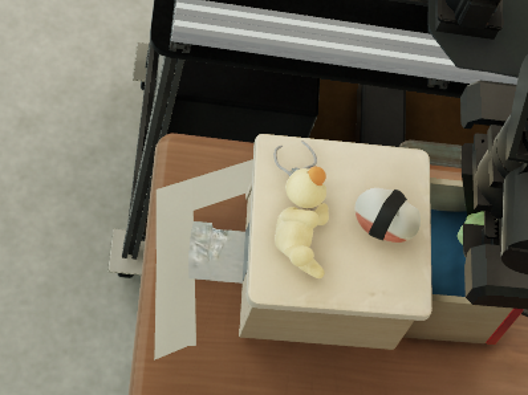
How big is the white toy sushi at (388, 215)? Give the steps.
True size ≈ 5.2 cm
Edges: (355, 215), (420, 215)
Size in pixels = 420 − 355 = 65 px
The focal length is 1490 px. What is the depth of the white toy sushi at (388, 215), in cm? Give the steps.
Distance from the camera = focal length × true size / size in pixels = 1490 × 5.2 / 65 = 119.2 cm
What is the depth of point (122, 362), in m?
1.888
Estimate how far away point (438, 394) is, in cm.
127.6
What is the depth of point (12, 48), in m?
2.062
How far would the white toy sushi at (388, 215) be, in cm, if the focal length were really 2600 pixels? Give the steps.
Distance from the camera = focal length × true size / size in pixels = 2600 × 5.2 / 65 = 208.0 cm
